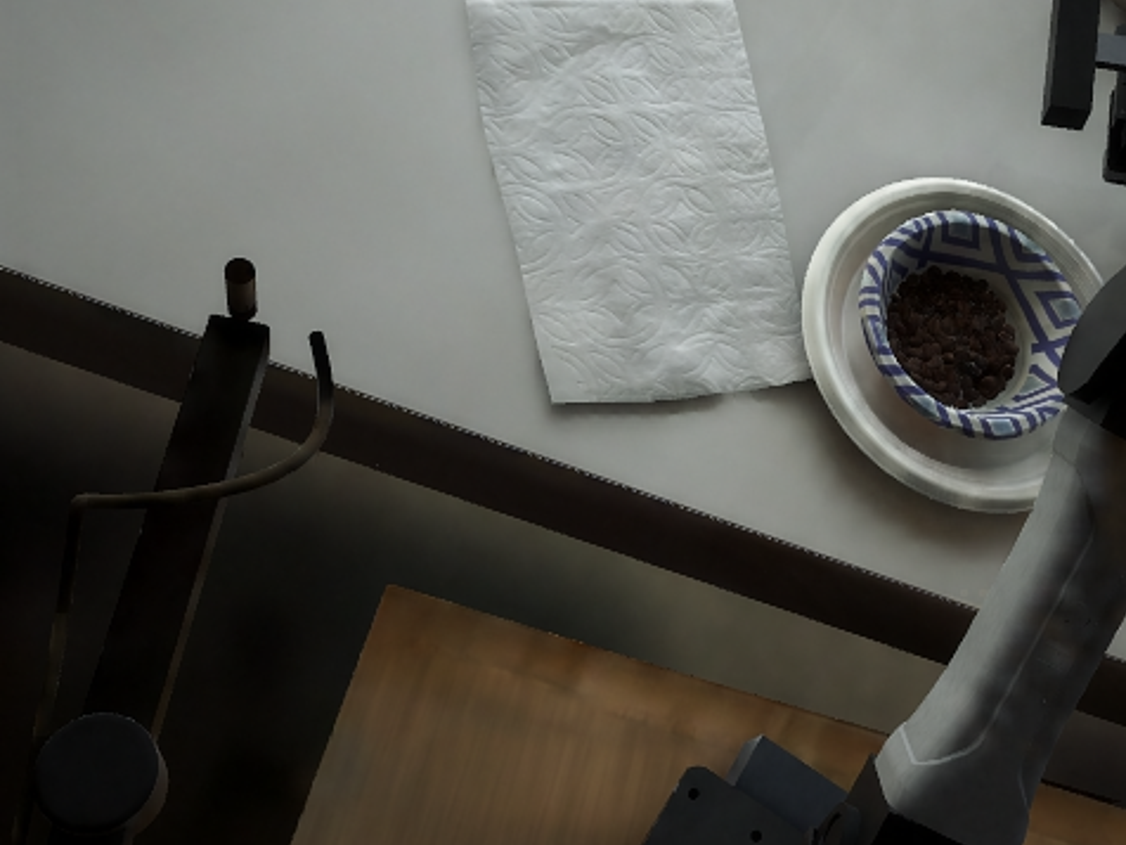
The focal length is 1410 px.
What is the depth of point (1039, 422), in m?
0.846
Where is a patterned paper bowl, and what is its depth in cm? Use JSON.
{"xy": [1001, 263], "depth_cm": 90.6}
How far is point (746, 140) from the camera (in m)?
0.908
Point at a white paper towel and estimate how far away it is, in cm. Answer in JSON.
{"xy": [689, 197], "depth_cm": 87.9}
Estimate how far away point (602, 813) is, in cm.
77.2
